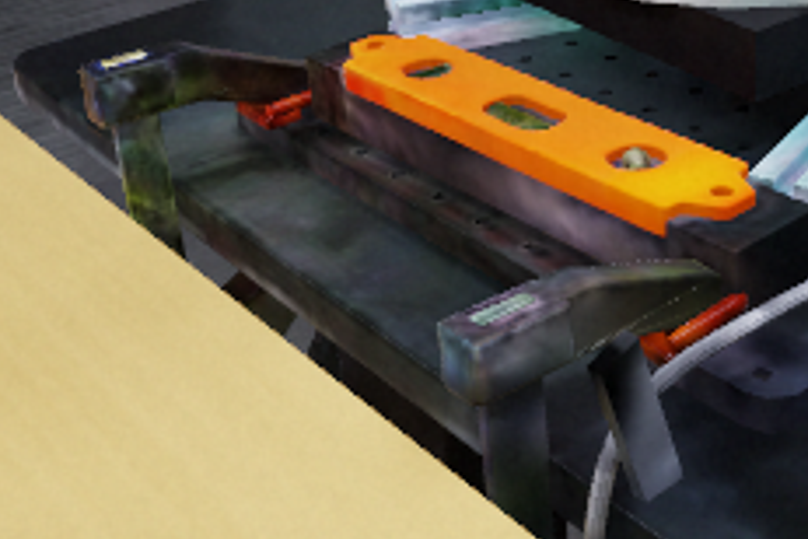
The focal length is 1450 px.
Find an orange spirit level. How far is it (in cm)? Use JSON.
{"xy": [456, 124], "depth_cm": 49.6}
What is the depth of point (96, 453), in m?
0.38
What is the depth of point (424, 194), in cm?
51.5
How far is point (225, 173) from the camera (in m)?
0.56
